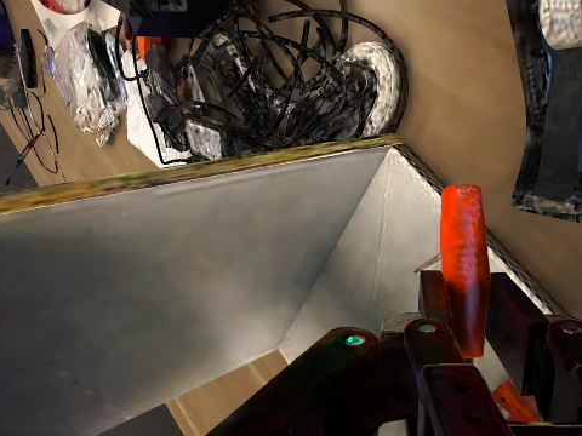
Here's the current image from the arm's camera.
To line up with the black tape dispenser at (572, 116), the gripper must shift right.
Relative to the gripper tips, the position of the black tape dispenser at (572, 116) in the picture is higher.
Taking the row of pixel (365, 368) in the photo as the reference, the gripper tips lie above it.
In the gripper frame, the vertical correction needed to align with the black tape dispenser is 5 centimeters up.
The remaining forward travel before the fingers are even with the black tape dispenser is 10 centimeters.
